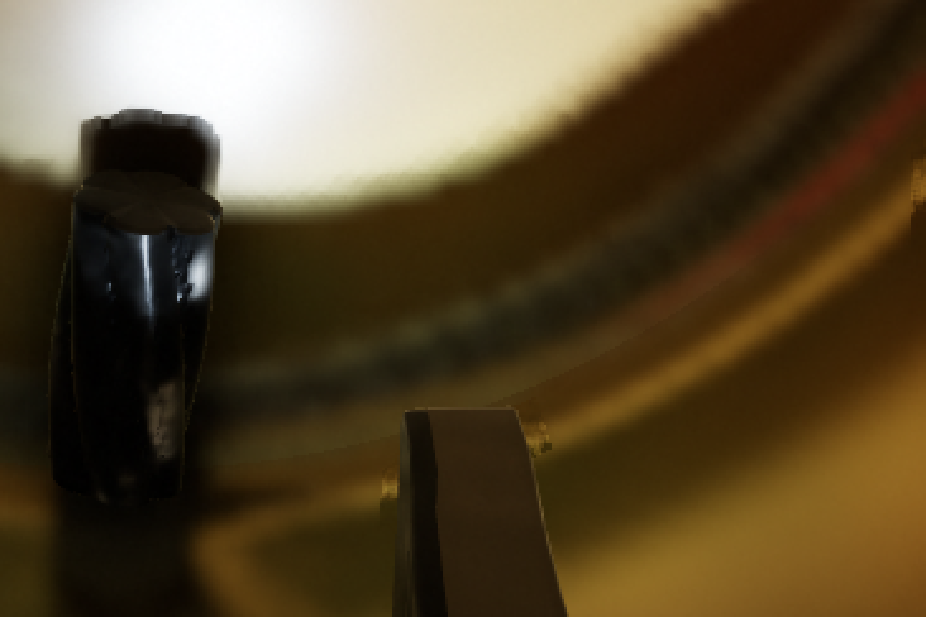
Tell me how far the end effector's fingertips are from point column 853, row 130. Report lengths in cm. 11.4 cm
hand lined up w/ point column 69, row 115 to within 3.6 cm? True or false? True
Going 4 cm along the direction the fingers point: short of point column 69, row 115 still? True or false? True
